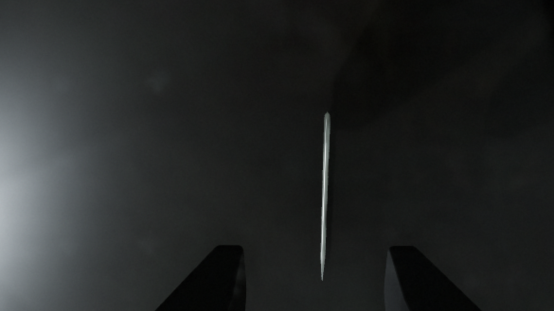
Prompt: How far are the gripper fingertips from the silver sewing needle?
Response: approximately 2 cm

